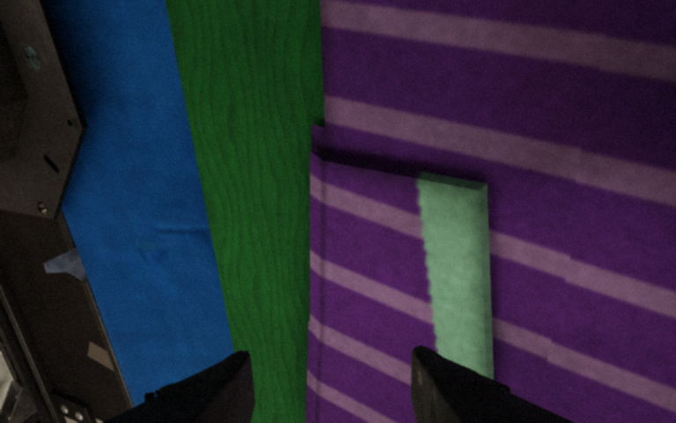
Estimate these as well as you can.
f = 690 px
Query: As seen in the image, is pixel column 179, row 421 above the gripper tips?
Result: No.
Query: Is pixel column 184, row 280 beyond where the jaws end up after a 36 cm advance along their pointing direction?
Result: No
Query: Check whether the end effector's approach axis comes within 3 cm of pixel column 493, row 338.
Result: No
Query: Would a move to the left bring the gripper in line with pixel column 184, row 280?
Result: Yes
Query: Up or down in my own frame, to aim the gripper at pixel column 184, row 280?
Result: Move the gripper down.
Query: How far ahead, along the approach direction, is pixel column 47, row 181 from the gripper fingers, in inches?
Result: 9.5 in more.
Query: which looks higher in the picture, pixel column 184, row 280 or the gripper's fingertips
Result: In the picture, pixel column 184, row 280 appears higher than the gripper's fingertips.
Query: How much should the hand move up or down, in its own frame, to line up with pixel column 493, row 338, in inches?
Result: Move the gripper 0.6 in down.
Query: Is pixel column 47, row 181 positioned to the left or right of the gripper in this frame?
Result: Confirmed: left.
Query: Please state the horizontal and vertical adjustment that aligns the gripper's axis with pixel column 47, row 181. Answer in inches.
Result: Shift 6.6 in left and 2.0 in down.
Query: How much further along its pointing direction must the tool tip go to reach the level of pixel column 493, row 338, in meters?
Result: That'd be 0.030 m.
